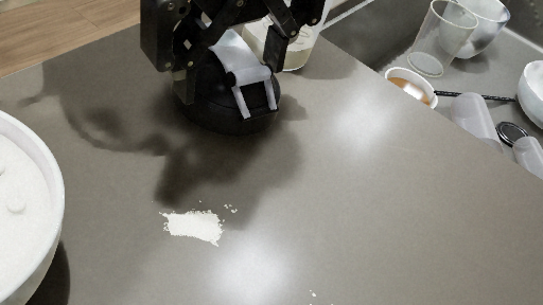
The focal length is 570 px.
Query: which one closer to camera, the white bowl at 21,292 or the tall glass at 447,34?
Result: white bowl
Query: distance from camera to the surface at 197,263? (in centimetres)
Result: 38.7
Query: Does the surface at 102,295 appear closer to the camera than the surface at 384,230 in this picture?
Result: Yep
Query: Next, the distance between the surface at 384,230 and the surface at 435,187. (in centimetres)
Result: 8.2
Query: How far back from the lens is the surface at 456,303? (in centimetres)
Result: 42.3
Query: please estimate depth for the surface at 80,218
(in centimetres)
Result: 38.6
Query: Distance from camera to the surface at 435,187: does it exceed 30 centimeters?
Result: Yep
